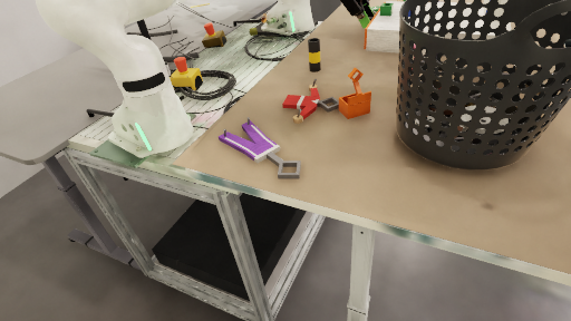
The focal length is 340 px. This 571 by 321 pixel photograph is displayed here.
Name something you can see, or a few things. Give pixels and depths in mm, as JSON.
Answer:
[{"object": "purple legs", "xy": [261, 145], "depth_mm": 569}, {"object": "black plastic basket", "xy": [525, 51], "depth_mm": 338}, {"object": "black yellow cylinder", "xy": [315, 41], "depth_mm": 740}]

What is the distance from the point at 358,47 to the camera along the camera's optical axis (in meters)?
0.868

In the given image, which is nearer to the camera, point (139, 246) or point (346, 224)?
point (139, 246)

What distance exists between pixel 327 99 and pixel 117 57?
423 millimetres

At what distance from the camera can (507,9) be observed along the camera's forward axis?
1.700ft

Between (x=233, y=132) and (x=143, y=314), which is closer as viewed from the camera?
(x=233, y=132)

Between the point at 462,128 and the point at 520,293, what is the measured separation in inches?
41.86

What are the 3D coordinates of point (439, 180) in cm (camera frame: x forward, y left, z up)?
(47.9, -21.8, -2.7)

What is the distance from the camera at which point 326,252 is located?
1.458 metres

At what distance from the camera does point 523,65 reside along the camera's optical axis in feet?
1.144

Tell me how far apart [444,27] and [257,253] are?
0.933 meters

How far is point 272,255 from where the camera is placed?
48.12 inches

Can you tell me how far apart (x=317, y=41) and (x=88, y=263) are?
1438 mm

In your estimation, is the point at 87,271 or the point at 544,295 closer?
the point at 544,295

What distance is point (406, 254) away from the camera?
1412mm

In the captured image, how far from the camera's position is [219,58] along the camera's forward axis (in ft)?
4.246

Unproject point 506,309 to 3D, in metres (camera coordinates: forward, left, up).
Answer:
(1.204, -0.784, -0.527)

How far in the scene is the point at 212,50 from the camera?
1.368 metres
